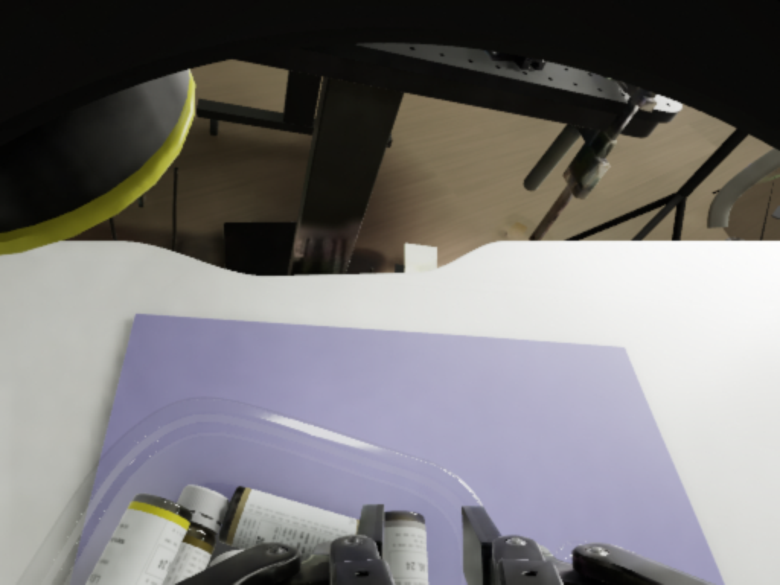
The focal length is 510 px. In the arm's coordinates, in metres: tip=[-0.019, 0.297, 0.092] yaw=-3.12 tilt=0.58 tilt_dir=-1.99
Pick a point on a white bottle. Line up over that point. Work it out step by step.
White bottle: at (151, 559)
Where the gripper would land: (392, 556)
Gap right in the image ≈ -0.088 m
Gap up in the image ≈ -0.005 m
Image right, in the arm's axes = (cos(yaw), sin(yaw)) = (cos(-3.12), sin(-3.12)) = (-1.000, -0.022)
Image up, in the arm's axes = (-sin(yaw), cos(yaw)) = (0.022, -1.000)
Move = gap right * image right + gap up * image up = -0.088 * (-1.000, -0.022) + (-0.005) * (0.022, -1.000) = (0.088, 0.007) m
Target = tip + move = (-0.019, 0.297) + (0.088, 0.007) = (0.069, 0.304) m
Distance to move = sqrt(0.088^2 + 0.007^2) = 0.088 m
Lined up before the move (within 0.02 m)? 0.088 >= 0.02, so no
